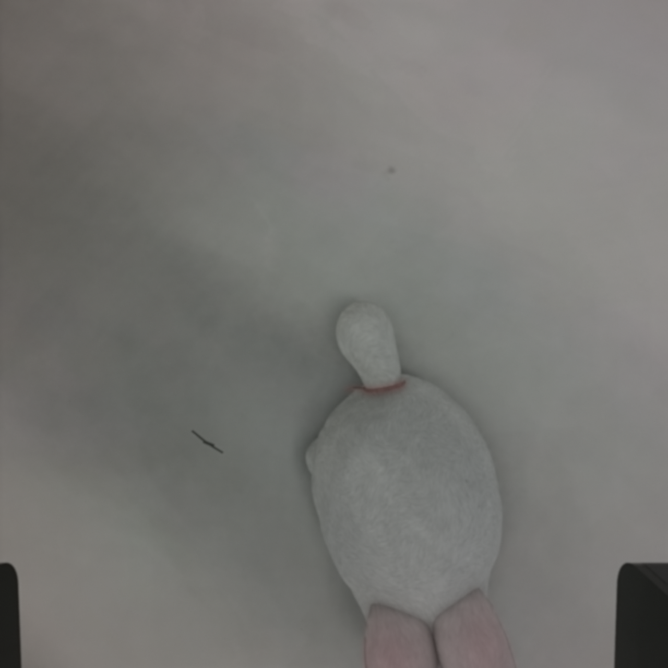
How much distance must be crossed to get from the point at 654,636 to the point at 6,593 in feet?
0.28

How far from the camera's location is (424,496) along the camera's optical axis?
223mm

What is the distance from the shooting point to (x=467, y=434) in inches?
9.38

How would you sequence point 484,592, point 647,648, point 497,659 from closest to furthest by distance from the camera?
point 647,648 < point 497,659 < point 484,592

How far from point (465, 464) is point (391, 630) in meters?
0.07

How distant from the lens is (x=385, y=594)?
23.3cm

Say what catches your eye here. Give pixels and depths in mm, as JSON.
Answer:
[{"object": "white rabbit doll", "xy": [409, 552], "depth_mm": 224}]

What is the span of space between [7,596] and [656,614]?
3.37 inches

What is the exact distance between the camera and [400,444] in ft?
0.75

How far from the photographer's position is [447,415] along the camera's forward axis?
23.8 cm

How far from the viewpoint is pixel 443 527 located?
22.3 centimetres

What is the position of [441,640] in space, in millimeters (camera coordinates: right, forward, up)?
(41, 228, -116)

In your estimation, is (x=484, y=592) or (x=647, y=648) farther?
(x=484, y=592)

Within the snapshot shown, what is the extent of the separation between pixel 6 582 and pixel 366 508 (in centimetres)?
15.9

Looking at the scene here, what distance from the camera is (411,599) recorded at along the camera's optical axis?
0.23 meters

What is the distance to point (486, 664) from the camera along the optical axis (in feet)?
0.73

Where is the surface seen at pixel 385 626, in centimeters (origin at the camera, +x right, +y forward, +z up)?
(2.0, 23.2, -11.3)

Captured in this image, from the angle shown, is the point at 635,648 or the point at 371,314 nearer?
the point at 635,648
